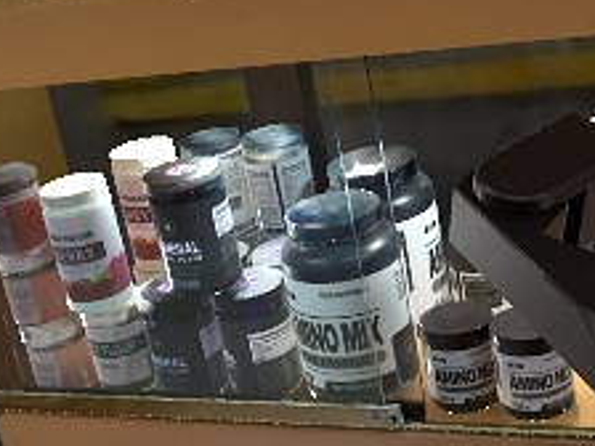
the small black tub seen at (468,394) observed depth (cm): 154
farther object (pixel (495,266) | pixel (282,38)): pixel (282,38)
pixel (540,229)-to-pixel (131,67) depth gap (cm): 35
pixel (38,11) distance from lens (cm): 151
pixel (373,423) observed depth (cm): 156
